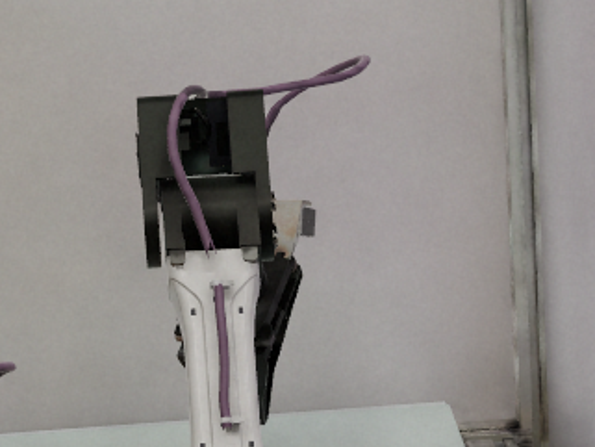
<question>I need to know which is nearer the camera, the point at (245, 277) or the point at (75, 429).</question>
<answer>The point at (245, 277).</answer>
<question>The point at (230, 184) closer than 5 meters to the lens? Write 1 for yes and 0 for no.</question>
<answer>1</answer>
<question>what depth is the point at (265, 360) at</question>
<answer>Approximately 3.9 meters.</answer>
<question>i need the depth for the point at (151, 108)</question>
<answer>Approximately 3.6 meters.</answer>
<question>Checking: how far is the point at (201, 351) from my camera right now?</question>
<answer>Approximately 3.5 meters.</answer>
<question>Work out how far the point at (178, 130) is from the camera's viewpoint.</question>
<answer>Approximately 3.6 meters.</answer>
